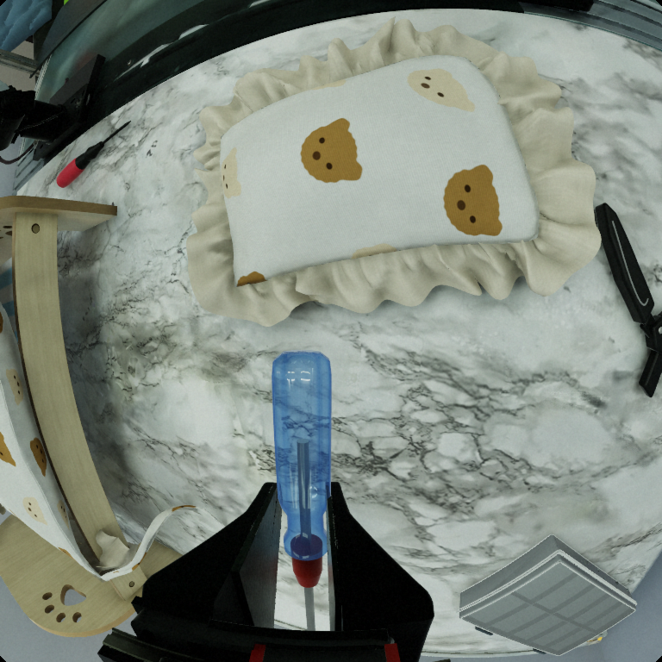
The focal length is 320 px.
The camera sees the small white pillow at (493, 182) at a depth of 13.6 cm.
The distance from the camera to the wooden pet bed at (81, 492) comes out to 24.3 cm.
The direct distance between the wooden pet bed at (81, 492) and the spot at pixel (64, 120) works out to 52.4 cm.
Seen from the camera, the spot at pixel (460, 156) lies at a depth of 13.4 cm.
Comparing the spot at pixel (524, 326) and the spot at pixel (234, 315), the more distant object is the spot at pixel (234, 315).
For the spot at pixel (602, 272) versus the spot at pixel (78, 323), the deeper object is the spot at pixel (78, 323).
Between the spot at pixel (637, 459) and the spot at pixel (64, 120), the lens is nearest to the spot at pixel (637, 459).
